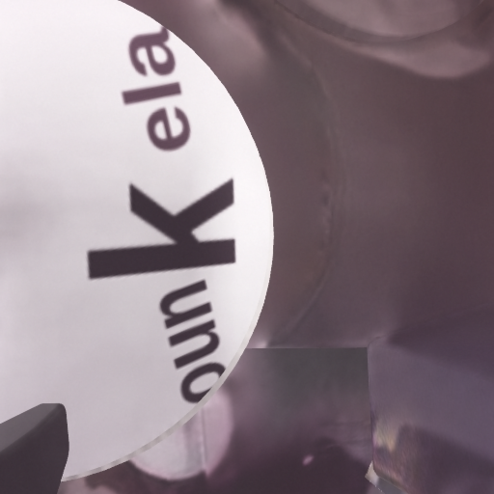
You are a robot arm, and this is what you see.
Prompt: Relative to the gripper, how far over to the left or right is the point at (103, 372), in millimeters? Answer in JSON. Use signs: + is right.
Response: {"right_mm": -53}

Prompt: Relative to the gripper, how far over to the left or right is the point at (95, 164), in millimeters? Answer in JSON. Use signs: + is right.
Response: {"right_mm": -54}

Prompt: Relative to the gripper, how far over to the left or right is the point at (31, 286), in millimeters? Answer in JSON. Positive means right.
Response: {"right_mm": -69}

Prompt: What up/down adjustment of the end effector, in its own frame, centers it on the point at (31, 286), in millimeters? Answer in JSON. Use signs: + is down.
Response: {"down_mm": -10}

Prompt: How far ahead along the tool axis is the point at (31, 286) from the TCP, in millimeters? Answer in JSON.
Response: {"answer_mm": 55}

